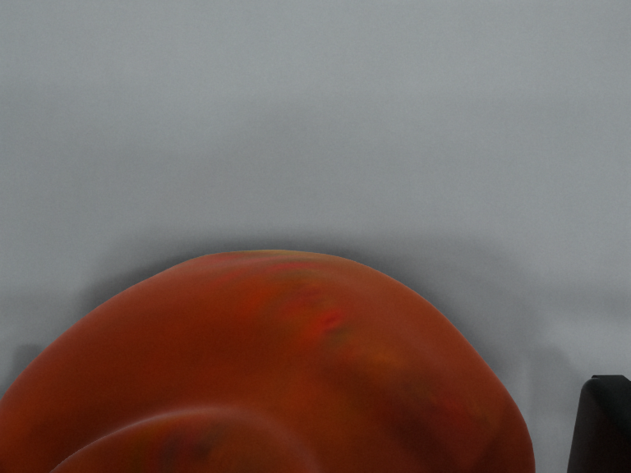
What depth does the camera see the spot at pixel (x=273, y=49) at, in metres? Just the number.

0.164

Find the depth of the spot at pixel (x=276, y=328). In metres, please. Just the number.

0.100

Which lies at a shorter distance from the camera: the spot at pixel (x=261, y=256) or the spot at pixel (x=569, y=359)?

spot at pixel (x=261, y=256)

Tell me how far into the scene the spot at pixel (x=548, y=305) sits, measured from the camera. In metres, please. Just the number.

0.153

Say whether the spot at pixel (x=326, y=237) is located less than 0.07 m from the camera that shot this. Write 1 for yes and 0 for no.

0

how far away is the spot at pixel (x=143, y=415) from the camera in this shot
In metres, please. Just the number.

0.089

Work out how far the spot at pixel (x=326, y=237) is from the spot at pixel (x=261, y=256). In metres, please. Just the number.

0.032

